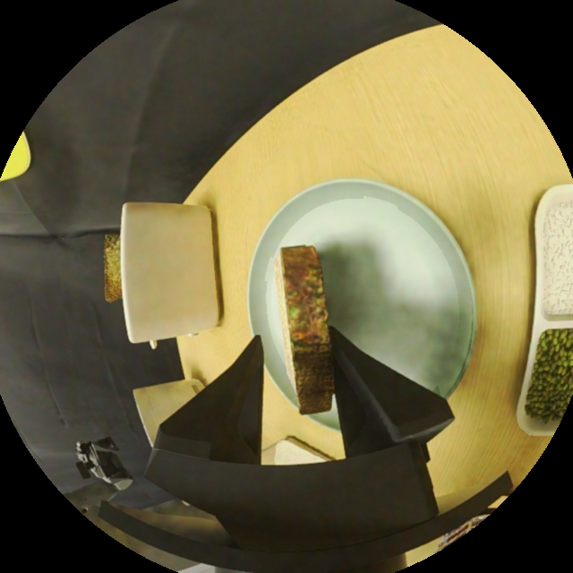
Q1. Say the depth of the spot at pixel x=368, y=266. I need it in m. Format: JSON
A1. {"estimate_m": 0.153}

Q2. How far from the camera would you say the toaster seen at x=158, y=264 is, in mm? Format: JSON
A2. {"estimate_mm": 267}

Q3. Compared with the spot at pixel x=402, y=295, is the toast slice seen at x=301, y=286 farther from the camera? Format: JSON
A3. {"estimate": false}

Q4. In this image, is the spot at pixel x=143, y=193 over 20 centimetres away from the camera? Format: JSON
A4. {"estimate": true}

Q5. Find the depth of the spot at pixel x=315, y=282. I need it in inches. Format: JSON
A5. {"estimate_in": 3.6}

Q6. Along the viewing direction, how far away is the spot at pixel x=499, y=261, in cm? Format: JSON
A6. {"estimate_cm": 8.5}

